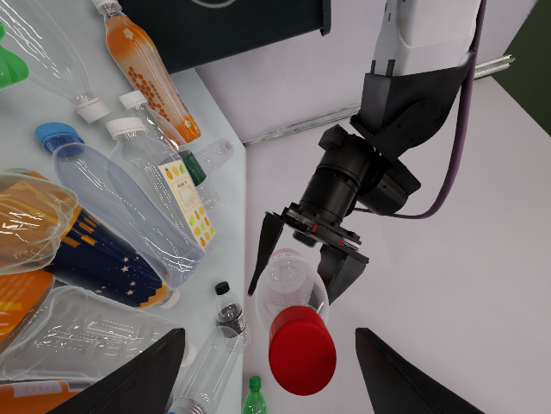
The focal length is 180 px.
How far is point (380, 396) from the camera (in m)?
0.068
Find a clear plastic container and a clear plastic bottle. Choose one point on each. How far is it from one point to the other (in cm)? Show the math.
Clear plastic container: pixel (222, 360), depth: about 31.0 cm
Clear plastic bottle: pixel (291, 282), depth: about 12.4 cm
Gap across the image: about 23.7 cm
Depth gap = 31.0 - 12.4 = 18.6 cm
Straight-line distance = sqrt(gap across the image^2 + depth gap^2) = sqrt(23.7^2 + 18.6^2) = 30.1 cm
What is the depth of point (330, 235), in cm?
17.3
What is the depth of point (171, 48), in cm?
32.9
